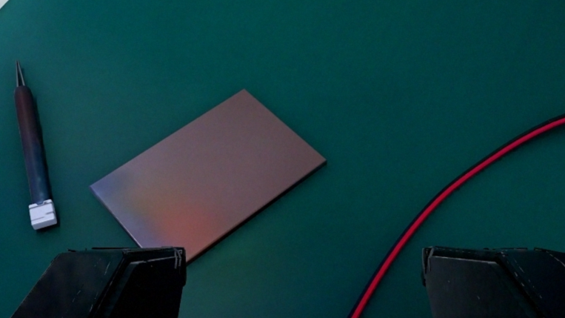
<question>In terms of distance to the camera, which is greater: the surface at (63, 267) or the surface at (50, 188)?</question>
<answer>surface at (50, 188)</answer>
<question>Work out how far the surface at (223, 287) is from the camera's viewpoint. Use mm. Just the number.</question>
<answer>271</answer>
<question>Distance between the surface at (223, 287) and the surface at (428, 66) please
Use mm. Just the number.</question>
<answer>161</answer>
<question>Say the depth of the surface at (64, 97). Use mm. Just the number.</question>
<answer>335</answer>
